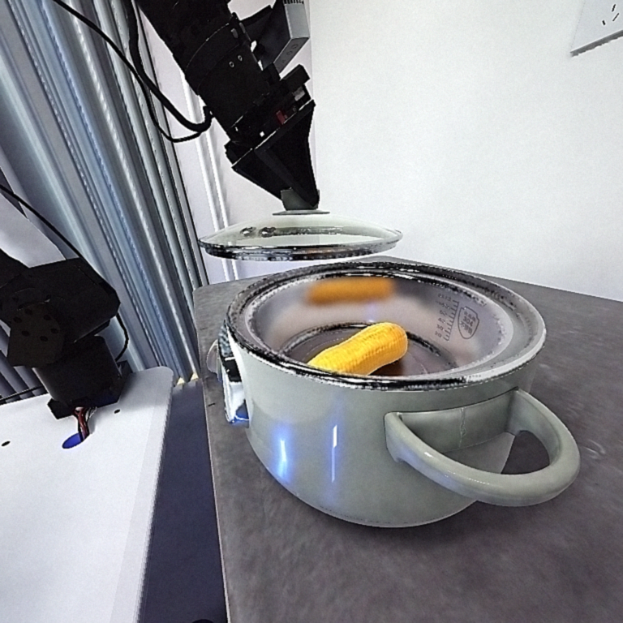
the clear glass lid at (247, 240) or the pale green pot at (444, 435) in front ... the pale green pot
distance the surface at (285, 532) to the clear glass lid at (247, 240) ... 22.0 cm
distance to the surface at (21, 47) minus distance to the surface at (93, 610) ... 64.1 cm
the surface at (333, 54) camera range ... 98.4 cm
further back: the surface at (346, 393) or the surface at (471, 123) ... the surface at (471, 123)
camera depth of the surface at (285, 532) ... 15.9 cm
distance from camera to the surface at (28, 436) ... 23.4 cm
